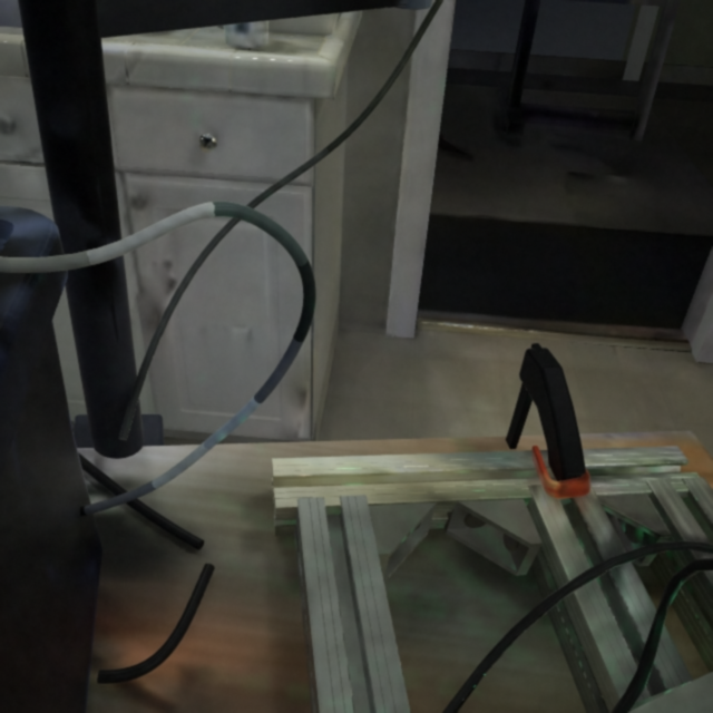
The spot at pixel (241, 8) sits 34.4 cm from the camera.
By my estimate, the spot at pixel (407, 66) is 168.0 cm from the camera.
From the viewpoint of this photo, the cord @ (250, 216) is 22.1 cm away.
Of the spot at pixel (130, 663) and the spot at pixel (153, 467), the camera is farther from the spot at pixel (153, 467).
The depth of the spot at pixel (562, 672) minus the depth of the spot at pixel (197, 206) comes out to 14.0 cm.
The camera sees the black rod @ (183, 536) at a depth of 39.3 cm.
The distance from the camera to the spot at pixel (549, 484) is 38.8 cm.
